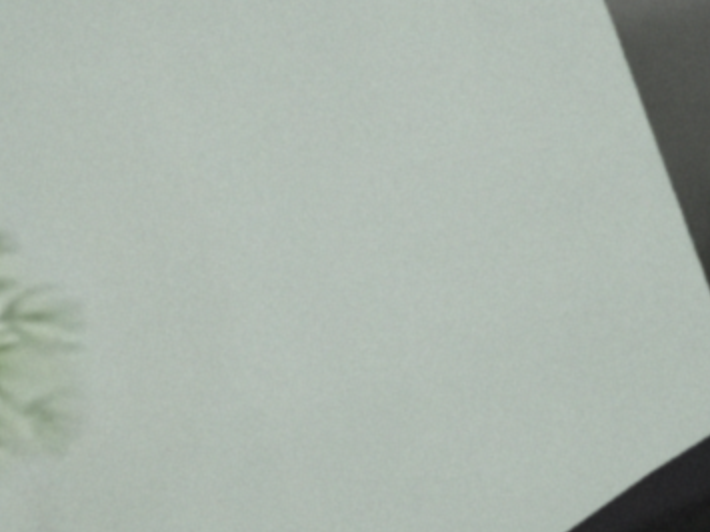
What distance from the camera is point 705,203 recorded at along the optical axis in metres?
1.860

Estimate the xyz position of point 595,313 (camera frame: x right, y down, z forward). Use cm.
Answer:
(4.4, 0.9, 101.5)

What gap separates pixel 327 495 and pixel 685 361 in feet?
0.233

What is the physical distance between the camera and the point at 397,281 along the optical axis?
3.341 feet

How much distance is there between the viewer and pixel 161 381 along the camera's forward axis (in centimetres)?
100.9

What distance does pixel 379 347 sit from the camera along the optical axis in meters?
1.012

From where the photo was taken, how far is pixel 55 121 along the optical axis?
103.4cm

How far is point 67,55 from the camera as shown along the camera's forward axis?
3.412 feet

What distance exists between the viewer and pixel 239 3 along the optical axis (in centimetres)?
104.5

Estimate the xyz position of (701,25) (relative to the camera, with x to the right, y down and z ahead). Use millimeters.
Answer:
(119, -83, 1891)

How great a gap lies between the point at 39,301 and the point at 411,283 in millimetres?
69

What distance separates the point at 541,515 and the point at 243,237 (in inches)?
3.10

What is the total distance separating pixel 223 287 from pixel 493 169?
56 millimetres

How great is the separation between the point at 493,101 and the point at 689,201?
0.829 metres

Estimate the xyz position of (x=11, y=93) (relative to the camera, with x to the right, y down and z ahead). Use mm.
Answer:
(-65, -33, 1036)

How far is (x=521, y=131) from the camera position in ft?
3.388

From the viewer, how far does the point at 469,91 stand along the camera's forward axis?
1.037 metres
